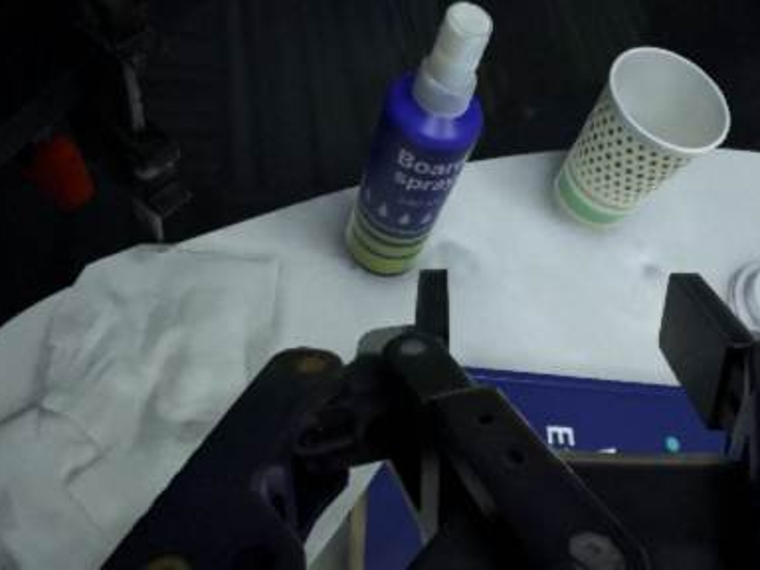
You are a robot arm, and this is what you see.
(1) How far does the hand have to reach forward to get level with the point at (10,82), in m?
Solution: 0.120 m
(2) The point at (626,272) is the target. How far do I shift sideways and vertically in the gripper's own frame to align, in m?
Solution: Right 0.111 m and down 0.125 m
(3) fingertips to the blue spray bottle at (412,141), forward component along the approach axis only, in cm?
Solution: 16.5 cm
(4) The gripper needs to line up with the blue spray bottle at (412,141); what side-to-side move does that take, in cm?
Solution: Left 4.2 cm
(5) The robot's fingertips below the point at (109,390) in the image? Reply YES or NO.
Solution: NO
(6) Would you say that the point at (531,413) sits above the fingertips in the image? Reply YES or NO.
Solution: NO
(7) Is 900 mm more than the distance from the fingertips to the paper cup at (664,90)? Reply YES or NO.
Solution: YES
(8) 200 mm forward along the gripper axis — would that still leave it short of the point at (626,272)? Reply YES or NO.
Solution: YES
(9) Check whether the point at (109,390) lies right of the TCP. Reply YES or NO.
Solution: NO
